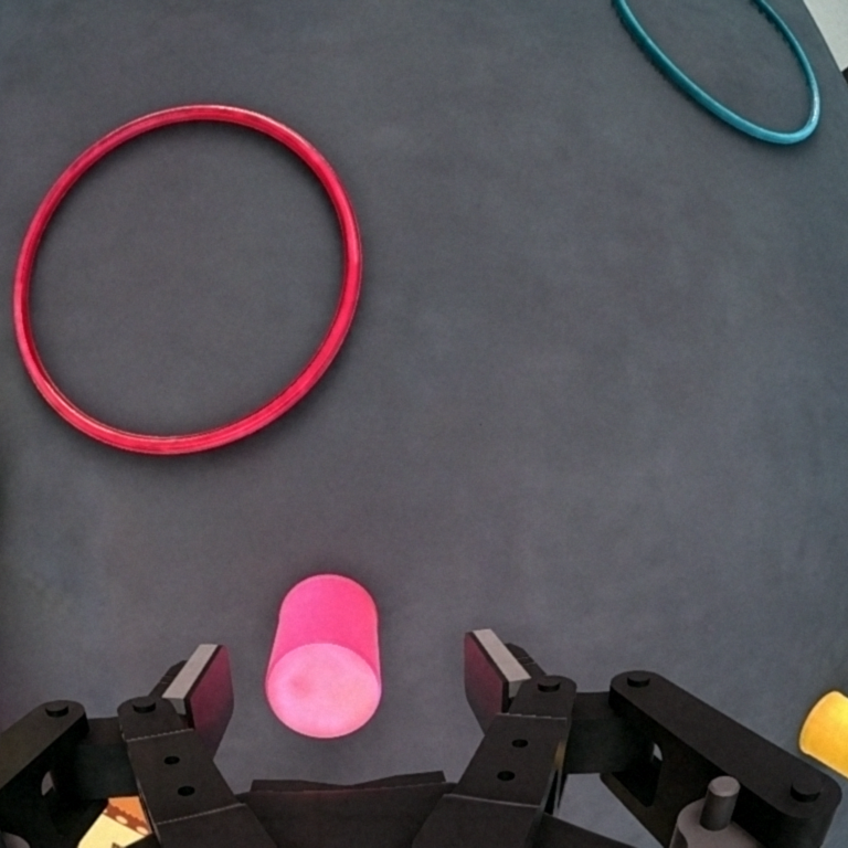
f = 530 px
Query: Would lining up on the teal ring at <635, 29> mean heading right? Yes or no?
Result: yes
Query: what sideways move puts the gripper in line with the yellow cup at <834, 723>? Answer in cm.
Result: right: 24.1 centimeters
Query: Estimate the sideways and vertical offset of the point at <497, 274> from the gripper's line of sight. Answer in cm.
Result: right: 5.3 centimeters / up: 12.3 centimeters
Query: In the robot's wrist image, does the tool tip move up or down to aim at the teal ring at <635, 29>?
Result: up
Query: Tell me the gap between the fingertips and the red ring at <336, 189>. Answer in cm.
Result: approx. 15.3 centimeters
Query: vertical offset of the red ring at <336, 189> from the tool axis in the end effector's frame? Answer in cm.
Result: up: 15.1 centimeters
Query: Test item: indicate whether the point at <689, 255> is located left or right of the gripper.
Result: right
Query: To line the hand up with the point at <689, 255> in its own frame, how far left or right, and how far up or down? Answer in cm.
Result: right: 13.9 centimeters / up: 13.9 centimeters
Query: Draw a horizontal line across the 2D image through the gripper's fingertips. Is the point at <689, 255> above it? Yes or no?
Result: yes
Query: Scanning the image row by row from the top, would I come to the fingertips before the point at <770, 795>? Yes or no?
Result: yes
